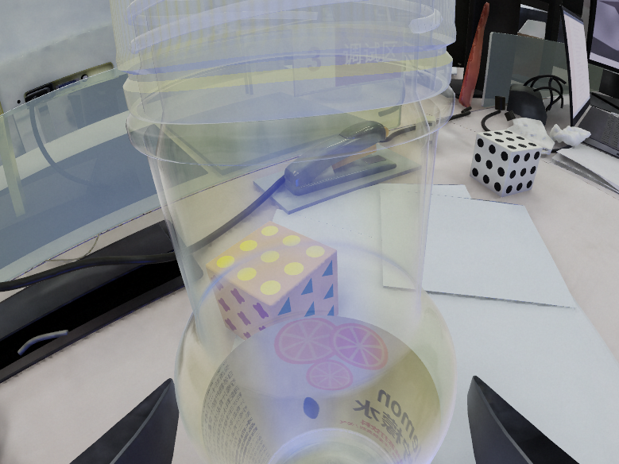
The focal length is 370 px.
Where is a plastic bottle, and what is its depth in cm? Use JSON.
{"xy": [334, 299], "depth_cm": 4.1}
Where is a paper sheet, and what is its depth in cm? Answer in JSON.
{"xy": [462, 252], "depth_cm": 30.6}
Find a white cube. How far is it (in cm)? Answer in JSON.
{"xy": [501, 152], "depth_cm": 36.1}
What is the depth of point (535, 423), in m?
0.189
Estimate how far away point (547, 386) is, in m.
0.207
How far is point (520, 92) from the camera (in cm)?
61.7
